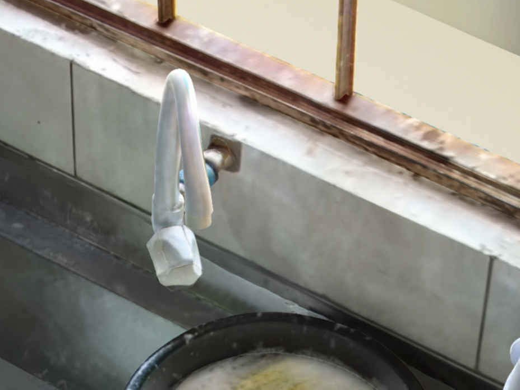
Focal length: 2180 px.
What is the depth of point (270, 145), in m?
1.958
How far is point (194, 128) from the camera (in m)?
1.709
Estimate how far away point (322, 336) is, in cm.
199.7
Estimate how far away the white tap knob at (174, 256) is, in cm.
193.8
